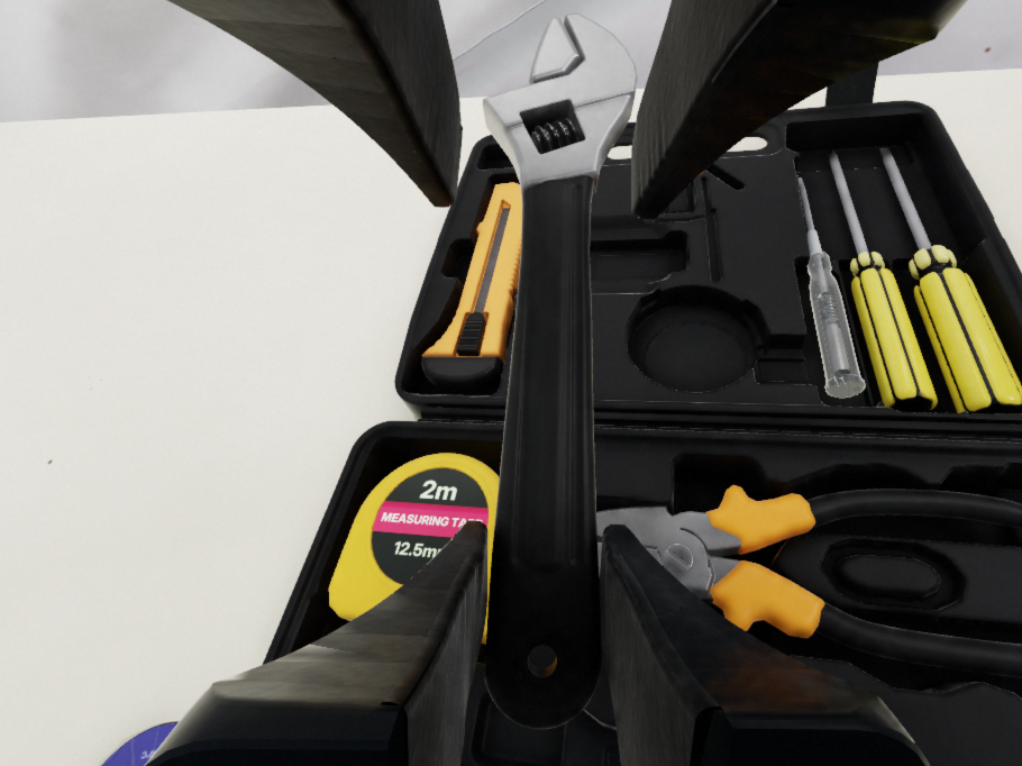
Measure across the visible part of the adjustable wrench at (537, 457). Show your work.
Real size ≈ 19.0 cm
Edges: (521, 725), (565, 15)
Size in the image = √((565 − 521)² + (725 − 15)²) = 711 px
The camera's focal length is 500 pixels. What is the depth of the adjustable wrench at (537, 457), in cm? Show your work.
Distance = focal length × real size / size in the image = 500 × 19.0 / 711 = 13.4 cm
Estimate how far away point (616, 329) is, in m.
0.229
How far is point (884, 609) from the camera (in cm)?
15.1
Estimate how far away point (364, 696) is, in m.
0.049
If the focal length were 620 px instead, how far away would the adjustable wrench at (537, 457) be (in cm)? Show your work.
Distance = focal length × real size / size in the image = 620 × 19.0 / 711 = 16.6 cm
